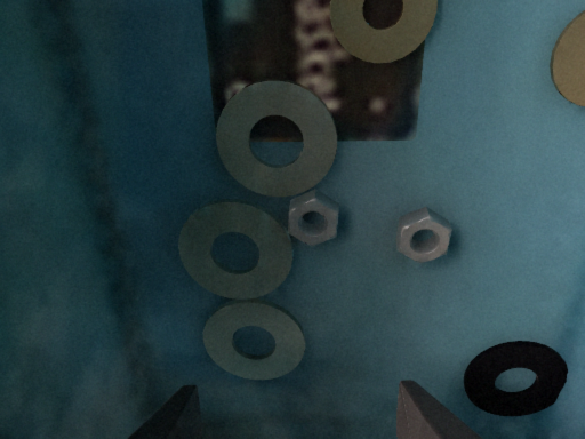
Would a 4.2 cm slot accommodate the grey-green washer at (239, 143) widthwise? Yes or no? yes
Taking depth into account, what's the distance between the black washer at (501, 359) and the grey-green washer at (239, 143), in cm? 7.9
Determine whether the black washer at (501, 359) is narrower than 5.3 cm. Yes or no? yes
